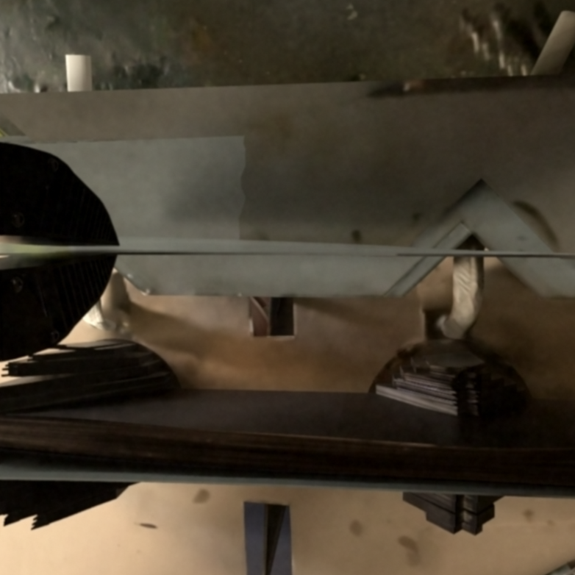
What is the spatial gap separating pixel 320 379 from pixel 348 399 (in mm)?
24

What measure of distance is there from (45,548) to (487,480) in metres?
0.272

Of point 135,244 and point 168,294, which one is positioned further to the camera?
point 168,294

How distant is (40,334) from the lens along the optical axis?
0.443 feet

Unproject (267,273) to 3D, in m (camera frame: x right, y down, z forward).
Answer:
(-0.010, -0.007, 0.263)

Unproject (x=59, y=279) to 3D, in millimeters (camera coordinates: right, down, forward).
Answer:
(-65, -2, 144)

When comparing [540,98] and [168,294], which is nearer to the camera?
[540,98]

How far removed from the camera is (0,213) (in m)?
0.118

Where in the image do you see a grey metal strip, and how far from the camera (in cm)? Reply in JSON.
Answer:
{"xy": [192, 248], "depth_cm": 18.2}

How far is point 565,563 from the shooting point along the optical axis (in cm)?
29.2

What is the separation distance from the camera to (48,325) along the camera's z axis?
138mm

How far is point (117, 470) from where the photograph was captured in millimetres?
237

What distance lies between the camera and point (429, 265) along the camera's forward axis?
0.818 ft

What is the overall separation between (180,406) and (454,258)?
0.161m

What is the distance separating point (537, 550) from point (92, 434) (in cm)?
24.7

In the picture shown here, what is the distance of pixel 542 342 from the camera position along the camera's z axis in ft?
0.942

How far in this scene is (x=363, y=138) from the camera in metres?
0.235

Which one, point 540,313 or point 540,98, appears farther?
point 540,313
